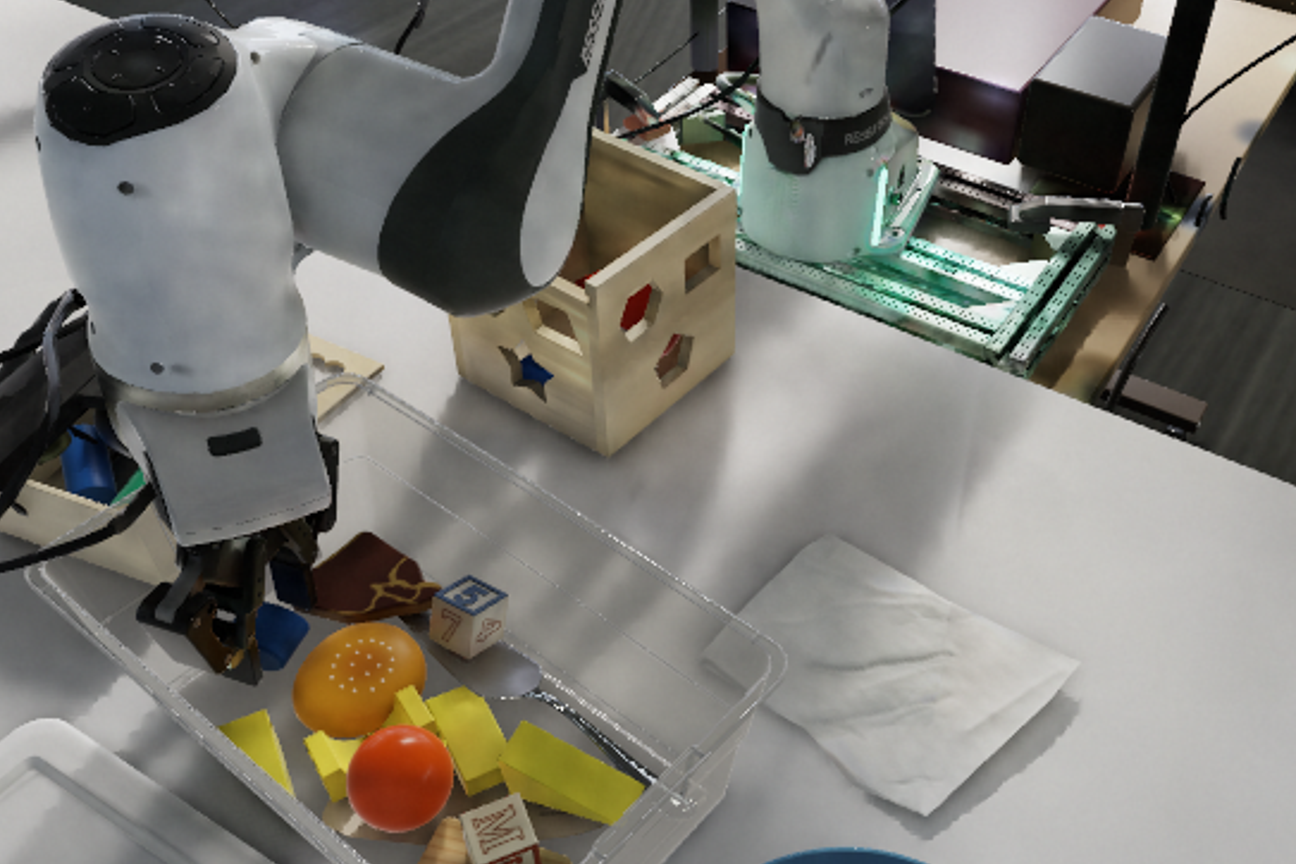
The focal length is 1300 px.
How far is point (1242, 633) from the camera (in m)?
0.782
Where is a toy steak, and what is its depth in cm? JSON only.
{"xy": [354, 574], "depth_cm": 76.0}
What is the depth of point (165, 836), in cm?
63.7
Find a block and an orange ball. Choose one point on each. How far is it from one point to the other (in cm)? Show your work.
Block: pixel (490, 834), depth ≈ 61.3 cm
Orange ball: pixel (421, 772), depth ≈ 62.8 cm
Offset in the image plane ≈ 4.5 cm
Depth offset = 62.8 - 61.3 = 1.5 cm
Straight-line distance = √(offset in the image plane² + depth offset²) = √(4.5² + 1.5²) = 4.7 cm
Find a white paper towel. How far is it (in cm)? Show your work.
Pixel: (946, 702)
Opposite edges: (743, 608), (1004, 743)
Apparent size = √((1004 - 743)² + (743 - 608)²) = 294 px
Real size ≈ 16.8 cm
Distance from the camera = focal length · real size / apparent size = 1300 · 16.8 / 294 = 74.3 cm
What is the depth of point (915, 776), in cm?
69.2
